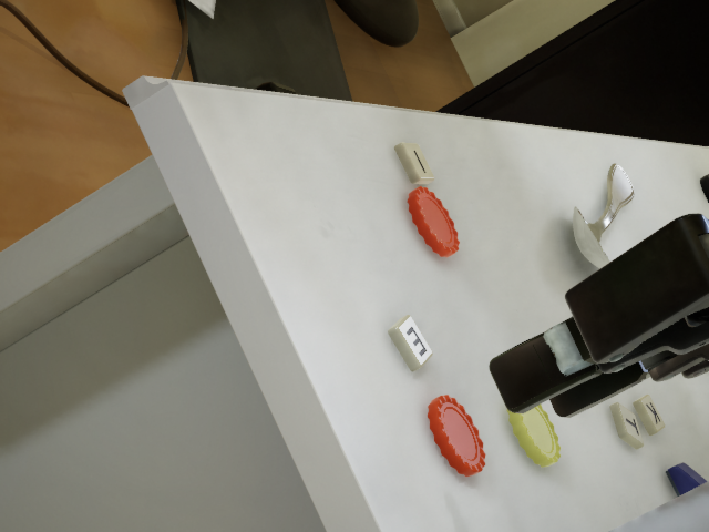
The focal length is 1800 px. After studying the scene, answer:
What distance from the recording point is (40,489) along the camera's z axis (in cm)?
71.9

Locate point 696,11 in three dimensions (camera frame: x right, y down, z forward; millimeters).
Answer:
(416, -309, 2189)

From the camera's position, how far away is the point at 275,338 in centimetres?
61.8

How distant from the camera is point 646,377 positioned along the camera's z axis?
688 mm

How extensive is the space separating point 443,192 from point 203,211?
20.6cm

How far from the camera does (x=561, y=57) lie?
89.65 inches

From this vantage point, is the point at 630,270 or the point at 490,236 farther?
the point at 490,236

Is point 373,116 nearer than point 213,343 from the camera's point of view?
No

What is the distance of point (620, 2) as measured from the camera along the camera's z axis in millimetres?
2250

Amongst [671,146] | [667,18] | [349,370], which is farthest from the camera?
[667,18]

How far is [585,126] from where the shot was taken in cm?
222.2

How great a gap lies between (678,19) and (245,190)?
164.1 centimetres

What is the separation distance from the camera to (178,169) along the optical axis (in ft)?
2.073

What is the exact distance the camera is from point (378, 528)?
60.4cm

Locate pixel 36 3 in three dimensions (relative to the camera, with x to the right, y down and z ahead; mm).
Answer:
(-338, -278, 1909)

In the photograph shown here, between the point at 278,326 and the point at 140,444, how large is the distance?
0.363 feet

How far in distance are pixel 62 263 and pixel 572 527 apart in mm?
243
